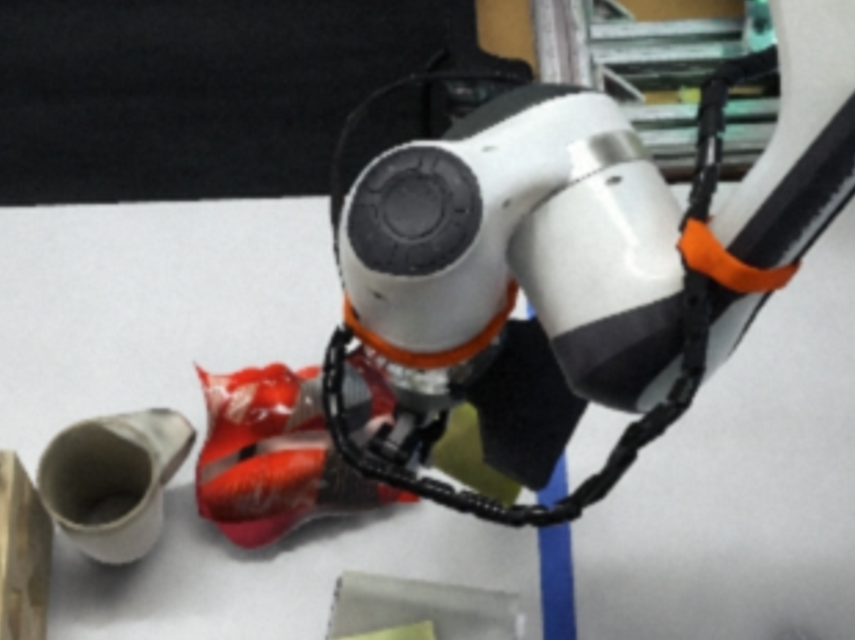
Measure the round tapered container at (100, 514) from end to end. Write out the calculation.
Physical span ≈ 9.9 cm
Opposite edges: (79, 546), (132, 411)
Span in the image = √((132 - 79)² + (546 - 411)²) = 145 px
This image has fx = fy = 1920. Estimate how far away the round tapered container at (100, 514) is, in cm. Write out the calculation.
Distance from the camera = focal length · physical span / span in the image = 1920 · 9.9 / 145 = 131.1 cm
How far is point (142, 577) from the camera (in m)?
1.37
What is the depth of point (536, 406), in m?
1.10
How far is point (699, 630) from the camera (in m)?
1.35
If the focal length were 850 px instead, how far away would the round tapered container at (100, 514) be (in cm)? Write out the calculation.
Distance from the camera = focal length · physical span / span in the image = 850 · 9.9 / 145 = 58.0 cm
